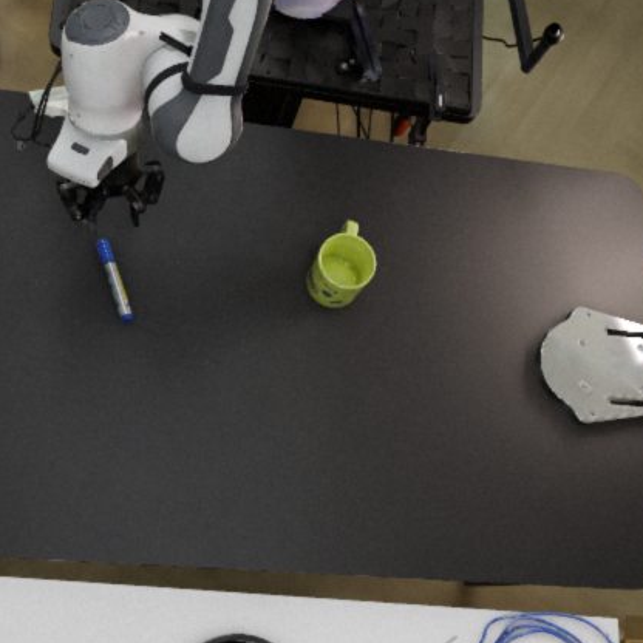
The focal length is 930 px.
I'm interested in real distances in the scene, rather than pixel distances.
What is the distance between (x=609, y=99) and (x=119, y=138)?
1830 millimetres

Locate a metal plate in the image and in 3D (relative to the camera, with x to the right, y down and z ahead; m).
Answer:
[597, 374], at (0.435, 0.085, 1.477)

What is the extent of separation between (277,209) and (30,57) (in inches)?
43.38

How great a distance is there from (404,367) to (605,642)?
0.518 m

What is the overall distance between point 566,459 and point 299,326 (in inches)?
18.29

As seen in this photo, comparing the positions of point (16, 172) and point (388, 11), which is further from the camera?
point (388, 11)

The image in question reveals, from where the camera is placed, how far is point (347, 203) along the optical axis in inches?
58.64

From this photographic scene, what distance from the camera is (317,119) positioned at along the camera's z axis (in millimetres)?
2365

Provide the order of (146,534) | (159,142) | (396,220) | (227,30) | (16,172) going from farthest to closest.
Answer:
(396,220) → (16,172) → (146,534) → (159,142) → (227,30)

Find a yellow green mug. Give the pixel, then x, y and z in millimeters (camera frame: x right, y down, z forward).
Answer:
(350,268), at (44, -82, 1448)

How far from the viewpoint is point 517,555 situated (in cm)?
138.5

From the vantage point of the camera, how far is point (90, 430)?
51.19 inches

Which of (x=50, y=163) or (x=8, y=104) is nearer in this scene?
(x=50, y=163)

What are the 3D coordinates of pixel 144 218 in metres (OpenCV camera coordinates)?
(-0.267, -0.155, 1.408)

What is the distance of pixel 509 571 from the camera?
54.14 inches

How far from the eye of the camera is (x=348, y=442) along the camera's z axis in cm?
137.8

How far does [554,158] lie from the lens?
248.6 centimetres

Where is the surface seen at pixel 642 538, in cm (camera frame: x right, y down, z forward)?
(49.6, 33.6, 143.6)

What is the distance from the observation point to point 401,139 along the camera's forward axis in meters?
2.401
